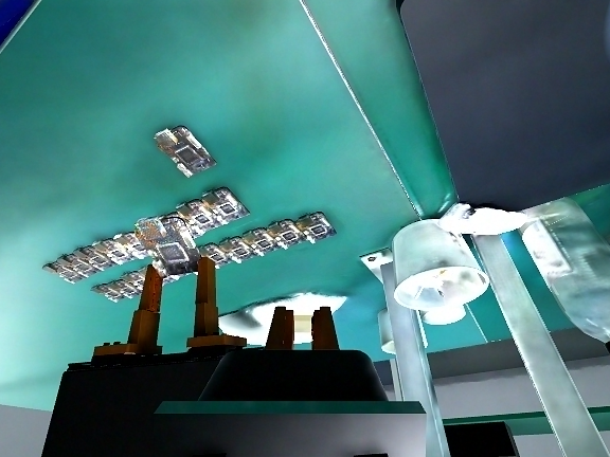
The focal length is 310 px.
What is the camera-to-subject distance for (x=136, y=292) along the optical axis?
54.7 cm

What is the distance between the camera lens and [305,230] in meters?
0.408

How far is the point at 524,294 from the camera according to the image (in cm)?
34.4

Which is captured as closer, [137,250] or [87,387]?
[87,387]

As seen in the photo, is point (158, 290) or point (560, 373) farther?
point (560, 373)

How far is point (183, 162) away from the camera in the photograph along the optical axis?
0.322 meters

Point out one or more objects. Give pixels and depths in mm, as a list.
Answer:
- long straight bar (510, 291): 353 mm
- white cloth (506, 221): 341 mm
- circuit board (171, 243): 227 mm
- clear plastic bottle (604, 294): 285 mm
- white plastic tub (425, 237): 372 mm

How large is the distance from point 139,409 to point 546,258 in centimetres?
39.8

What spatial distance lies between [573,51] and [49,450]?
0.434 meters

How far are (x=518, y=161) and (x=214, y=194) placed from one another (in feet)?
1.034

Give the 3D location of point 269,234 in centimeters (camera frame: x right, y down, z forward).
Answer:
(-4.8, 0.8, 41.4)

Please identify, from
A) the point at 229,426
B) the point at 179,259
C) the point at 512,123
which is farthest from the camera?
the point at 512,123

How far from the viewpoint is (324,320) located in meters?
0.112

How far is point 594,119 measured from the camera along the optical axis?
0.263 meters

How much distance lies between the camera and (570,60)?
22.7 cm

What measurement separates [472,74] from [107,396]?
33.6cm

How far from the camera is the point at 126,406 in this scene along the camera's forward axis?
0.187 meters

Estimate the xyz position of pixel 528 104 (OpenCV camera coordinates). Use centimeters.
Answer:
(18.3, -10.2, 25.3)
